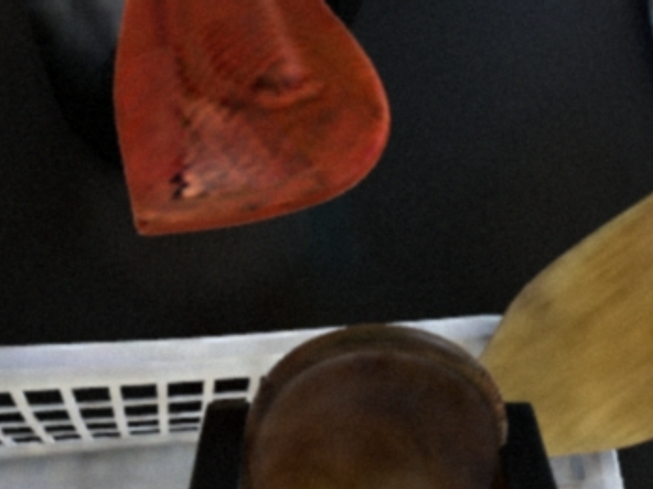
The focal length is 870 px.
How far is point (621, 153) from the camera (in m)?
0.430
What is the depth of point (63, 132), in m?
0.384
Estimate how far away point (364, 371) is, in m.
0.126
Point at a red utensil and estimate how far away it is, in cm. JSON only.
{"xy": [196, 111], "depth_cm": 17.2}
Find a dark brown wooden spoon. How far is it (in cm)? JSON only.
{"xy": [352, 452], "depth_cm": 14.6}
